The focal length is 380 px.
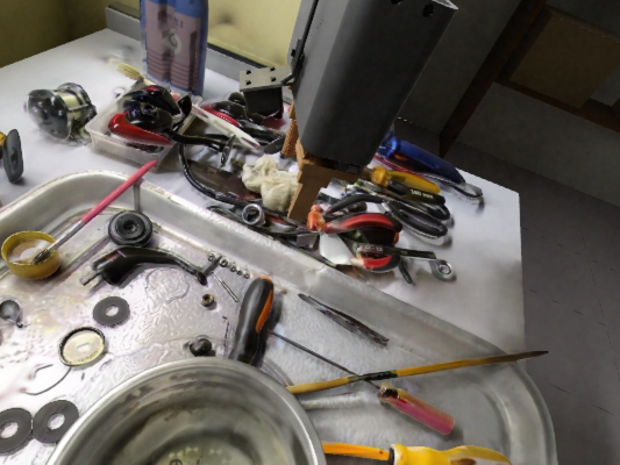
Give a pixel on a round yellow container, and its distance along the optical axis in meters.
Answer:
[14, 256], 0.274 meters

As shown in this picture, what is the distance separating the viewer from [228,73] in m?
0.552

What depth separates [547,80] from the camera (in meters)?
1.784

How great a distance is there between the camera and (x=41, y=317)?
26.4 centimetres

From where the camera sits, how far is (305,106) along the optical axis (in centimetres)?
21.1

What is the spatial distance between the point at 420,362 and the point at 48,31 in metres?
0.685

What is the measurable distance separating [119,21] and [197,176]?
0.326 metres

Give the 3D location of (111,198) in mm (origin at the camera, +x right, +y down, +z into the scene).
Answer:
(-165, -29, 313)

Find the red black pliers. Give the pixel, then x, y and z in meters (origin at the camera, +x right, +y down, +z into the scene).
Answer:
[332,247], at (0.022, 0.014, 0.368)

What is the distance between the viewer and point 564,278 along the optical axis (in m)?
1.741

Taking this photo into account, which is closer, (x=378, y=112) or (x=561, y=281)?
(x=378, y=112)

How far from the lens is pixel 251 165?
401mm

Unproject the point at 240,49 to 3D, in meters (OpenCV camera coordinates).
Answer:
(-0.102, -0.269, 0.552)

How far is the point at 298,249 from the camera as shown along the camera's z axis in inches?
14.42

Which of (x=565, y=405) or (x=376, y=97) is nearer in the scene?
(x=376, y=97)

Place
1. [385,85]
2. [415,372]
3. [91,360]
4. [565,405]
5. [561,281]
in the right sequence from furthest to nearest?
[561,281], [565,405], [415,372], [91,360], [385,85]

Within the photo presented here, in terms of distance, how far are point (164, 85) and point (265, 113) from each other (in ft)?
0.873

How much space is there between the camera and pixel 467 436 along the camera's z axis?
289mm

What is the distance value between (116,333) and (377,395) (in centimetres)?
19.7
